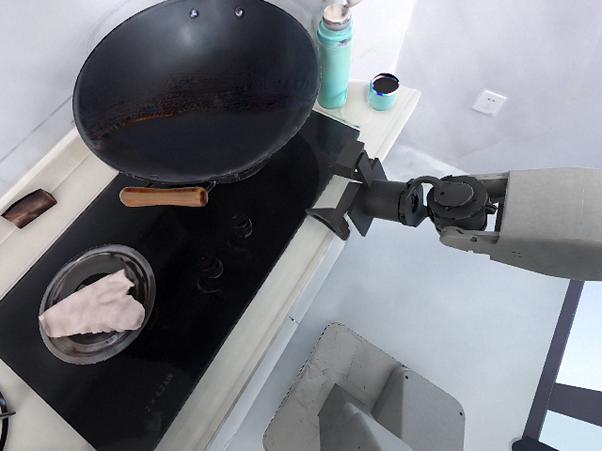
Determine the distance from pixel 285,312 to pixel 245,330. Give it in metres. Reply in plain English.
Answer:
About 0.076 m.
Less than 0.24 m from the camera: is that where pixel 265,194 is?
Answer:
no
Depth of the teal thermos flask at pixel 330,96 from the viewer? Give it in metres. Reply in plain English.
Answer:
The teal thermos flask at pixel 330,96 sits about 0.635 m away.
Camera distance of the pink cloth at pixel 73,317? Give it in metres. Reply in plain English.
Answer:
Somewhere near 0.485 m.
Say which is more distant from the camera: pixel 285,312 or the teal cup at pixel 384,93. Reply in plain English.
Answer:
The teal cup at pixel 384,93, it's more distant.
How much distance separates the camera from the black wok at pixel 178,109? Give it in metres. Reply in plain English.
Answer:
0.602 m or so.
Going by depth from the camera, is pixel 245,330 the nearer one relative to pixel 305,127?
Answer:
yes
